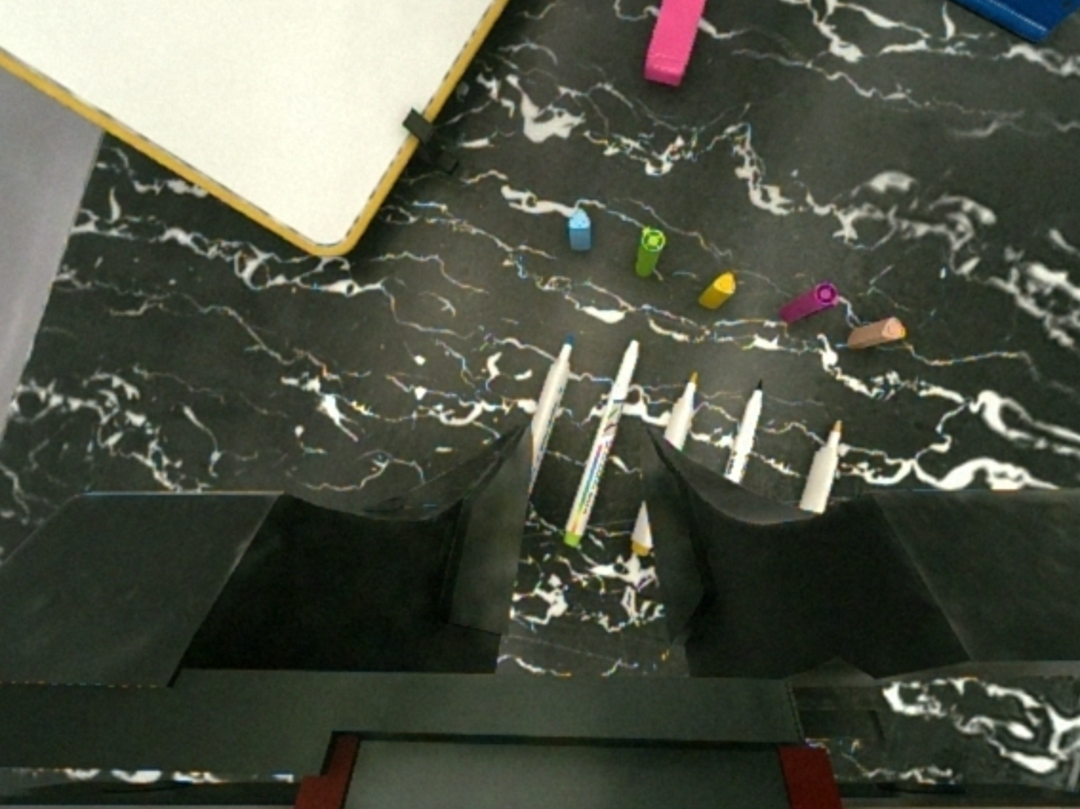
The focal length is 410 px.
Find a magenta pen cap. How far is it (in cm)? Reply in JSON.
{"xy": [823, 292], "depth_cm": 21.2}
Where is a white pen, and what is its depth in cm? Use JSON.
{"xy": [814, 495], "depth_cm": 23.9}
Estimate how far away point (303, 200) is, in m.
0.225
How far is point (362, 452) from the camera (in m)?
0.261
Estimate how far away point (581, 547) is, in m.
0.253
